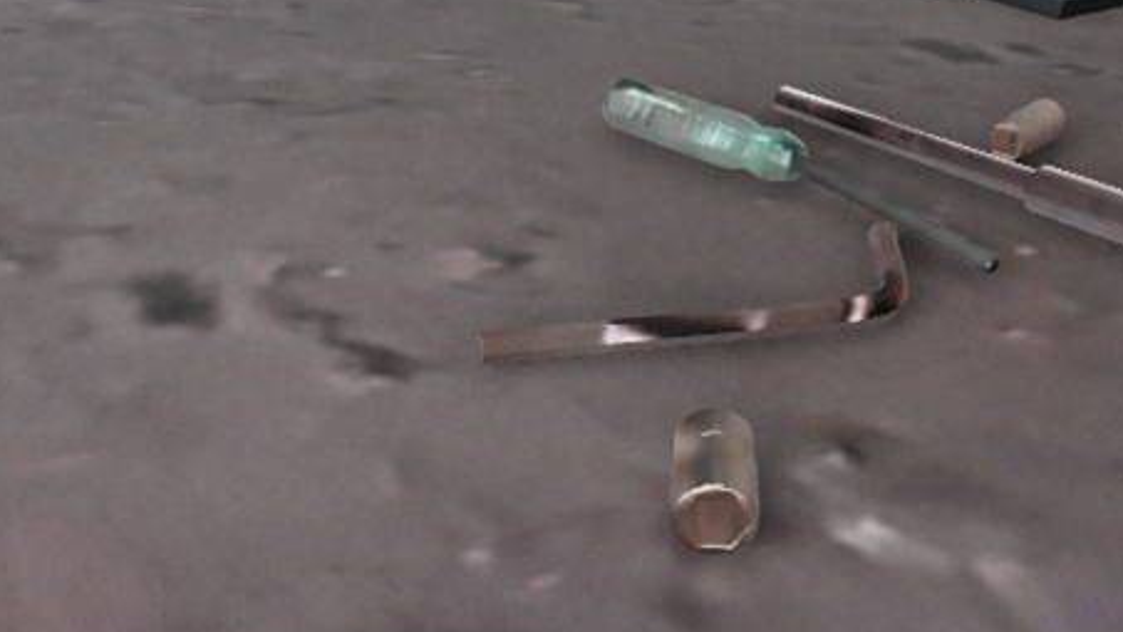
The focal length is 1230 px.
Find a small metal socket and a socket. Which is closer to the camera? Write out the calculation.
Small metal socket: pixel (710, 482), depth ~ 20.0 cm
Socket: pixel (1030, 132), depth ~ 34.6 cm
Comparison: 20.0 < 34.6
Answer: small metal socket
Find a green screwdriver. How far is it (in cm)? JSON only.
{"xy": [630, 107], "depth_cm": 36.4}
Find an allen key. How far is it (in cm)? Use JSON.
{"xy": [534, 338], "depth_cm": 26.0}
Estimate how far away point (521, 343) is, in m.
0.260
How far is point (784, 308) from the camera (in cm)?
26.7
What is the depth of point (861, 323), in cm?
27.0
